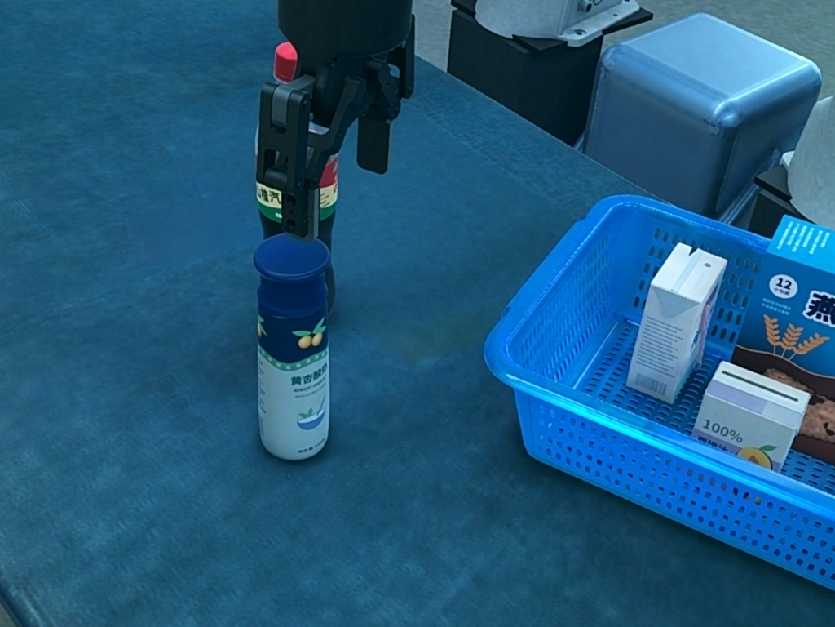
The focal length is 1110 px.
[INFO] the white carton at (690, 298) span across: 2.1 inches.
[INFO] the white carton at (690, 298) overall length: 4.8 inches.
